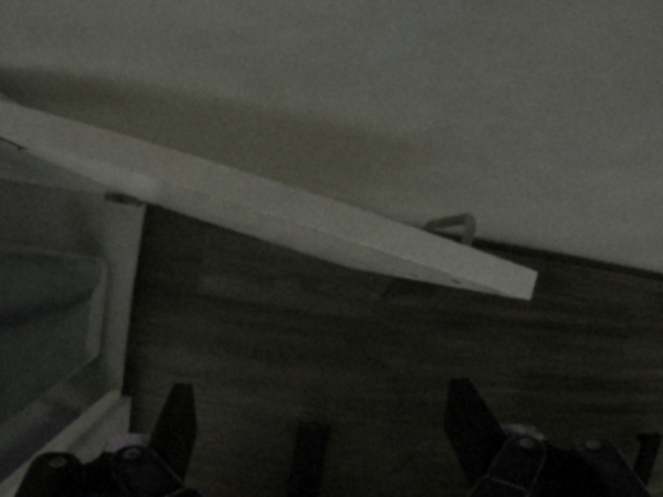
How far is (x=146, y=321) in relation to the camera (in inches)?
40.50

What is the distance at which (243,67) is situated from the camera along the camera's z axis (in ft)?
0.868

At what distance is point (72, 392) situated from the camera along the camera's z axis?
2.890 feet

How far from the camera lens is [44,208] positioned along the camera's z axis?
34.57 inches

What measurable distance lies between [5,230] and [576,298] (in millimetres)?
1423

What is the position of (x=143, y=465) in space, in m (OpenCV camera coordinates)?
(-0.044, 0.052, 0.098)

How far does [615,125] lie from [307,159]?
0.328m

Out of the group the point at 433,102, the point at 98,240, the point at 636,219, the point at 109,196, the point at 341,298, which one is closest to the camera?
the point at 433,102

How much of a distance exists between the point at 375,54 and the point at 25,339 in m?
0.576

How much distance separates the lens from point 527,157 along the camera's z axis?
35.8cm

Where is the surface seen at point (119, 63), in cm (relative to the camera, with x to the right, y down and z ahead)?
(-13.7, -12.2, 27.1)

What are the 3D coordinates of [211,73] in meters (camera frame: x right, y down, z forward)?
(-0.075, -0.112, 0.280)

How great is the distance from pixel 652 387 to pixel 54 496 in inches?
63.04

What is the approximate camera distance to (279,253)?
3.509 ft

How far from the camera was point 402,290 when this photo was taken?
1105 millimetres

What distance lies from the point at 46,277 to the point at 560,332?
1.185 m

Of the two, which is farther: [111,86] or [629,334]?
[629,334]

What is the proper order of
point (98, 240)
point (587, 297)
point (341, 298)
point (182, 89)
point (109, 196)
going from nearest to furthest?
point (182, 89)
point (109, 196)
point (98, 240)
point (341, 298)
point (587, 297)

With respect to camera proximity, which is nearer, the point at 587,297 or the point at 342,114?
the point at 342,114

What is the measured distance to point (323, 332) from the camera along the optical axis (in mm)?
1080

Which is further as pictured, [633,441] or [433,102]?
[633,441]

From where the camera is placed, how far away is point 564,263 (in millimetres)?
1160

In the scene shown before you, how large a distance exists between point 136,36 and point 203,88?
0.084m
